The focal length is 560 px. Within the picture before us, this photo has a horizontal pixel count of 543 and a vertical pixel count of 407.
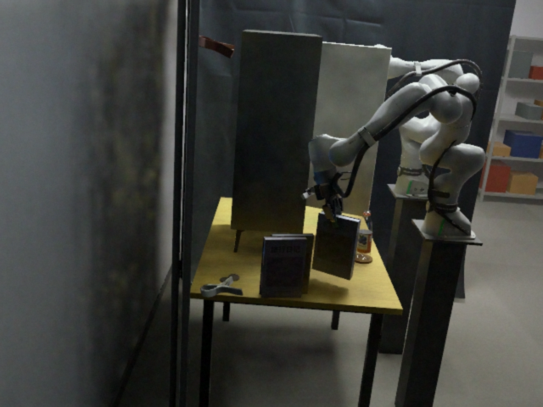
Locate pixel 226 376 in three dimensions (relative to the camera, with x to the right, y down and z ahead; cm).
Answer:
(-23.3, 88.4, 288.3)

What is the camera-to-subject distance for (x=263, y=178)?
237.6cm

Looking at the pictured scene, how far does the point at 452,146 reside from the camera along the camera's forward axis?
2.195 m

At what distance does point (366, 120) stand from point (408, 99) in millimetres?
581

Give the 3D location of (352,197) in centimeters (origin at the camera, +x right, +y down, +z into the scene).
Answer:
(38.6, -2.6, 268.1)

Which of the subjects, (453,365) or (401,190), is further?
(453,365)

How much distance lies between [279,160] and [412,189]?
0.871 m

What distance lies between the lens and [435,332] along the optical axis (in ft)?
8.192

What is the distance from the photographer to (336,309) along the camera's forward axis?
2.117 m

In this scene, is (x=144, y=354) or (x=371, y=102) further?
(x=144, y=354)

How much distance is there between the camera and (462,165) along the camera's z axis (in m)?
2.237

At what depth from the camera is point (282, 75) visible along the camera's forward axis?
2.245 m

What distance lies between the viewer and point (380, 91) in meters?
2.505

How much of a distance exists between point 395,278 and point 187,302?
1.812 meters

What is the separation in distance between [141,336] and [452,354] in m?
1.768

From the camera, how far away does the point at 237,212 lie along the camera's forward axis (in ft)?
7.951

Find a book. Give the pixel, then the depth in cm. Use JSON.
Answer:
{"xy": [341, 243], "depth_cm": 219.1}

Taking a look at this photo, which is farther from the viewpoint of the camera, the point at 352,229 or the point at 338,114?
the point at 338,114
